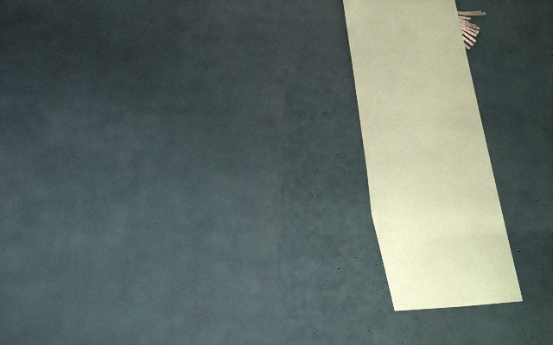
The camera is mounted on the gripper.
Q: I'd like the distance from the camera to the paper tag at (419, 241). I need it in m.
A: 0.347m
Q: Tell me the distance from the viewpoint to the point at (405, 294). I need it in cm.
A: 33.5cm
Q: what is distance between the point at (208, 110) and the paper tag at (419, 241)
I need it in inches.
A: 5.5in
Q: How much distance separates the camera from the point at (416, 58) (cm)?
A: 39.5cm
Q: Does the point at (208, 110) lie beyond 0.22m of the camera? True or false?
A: true
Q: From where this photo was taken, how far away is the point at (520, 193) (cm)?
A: 36.0cm
